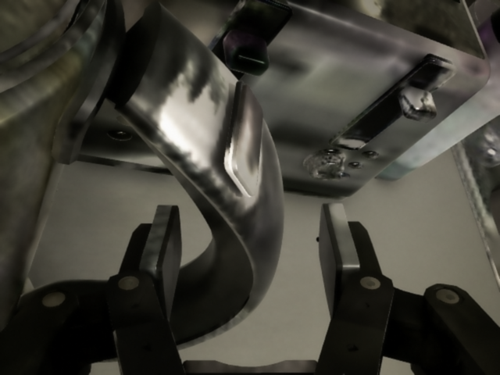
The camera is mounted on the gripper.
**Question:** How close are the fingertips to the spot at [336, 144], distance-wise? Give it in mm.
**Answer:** 218 mm

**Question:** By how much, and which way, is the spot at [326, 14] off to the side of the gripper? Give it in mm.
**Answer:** Right: 40 mm

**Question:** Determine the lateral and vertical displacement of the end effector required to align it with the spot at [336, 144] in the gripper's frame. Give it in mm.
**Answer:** Right: 61 mm, down: 62 mm

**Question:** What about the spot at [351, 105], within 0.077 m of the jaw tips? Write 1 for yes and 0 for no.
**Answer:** 0

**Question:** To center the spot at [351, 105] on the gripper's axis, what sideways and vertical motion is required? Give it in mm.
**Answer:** Right: 64 mm, down: 24 mm

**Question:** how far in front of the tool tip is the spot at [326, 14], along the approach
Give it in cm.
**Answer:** 13 cm

